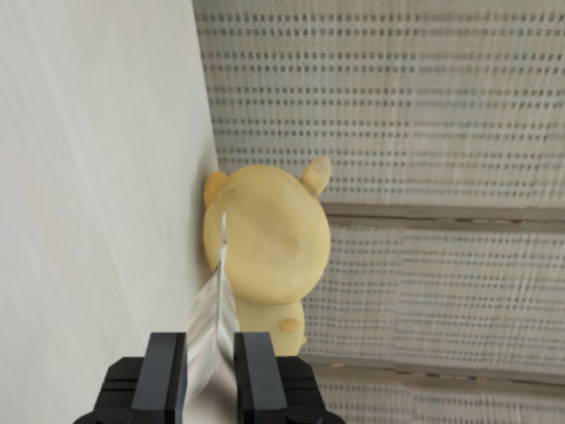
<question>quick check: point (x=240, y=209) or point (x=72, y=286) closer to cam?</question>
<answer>point (x=72, y=286)</answer>
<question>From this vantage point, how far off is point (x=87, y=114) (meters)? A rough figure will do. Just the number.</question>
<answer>0.40</answer>
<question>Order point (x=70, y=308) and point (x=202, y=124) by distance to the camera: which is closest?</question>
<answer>point (x=70, y=308)</answer>
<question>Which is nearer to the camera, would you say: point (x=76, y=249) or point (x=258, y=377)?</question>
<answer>point (x=258, y=377)</answer>
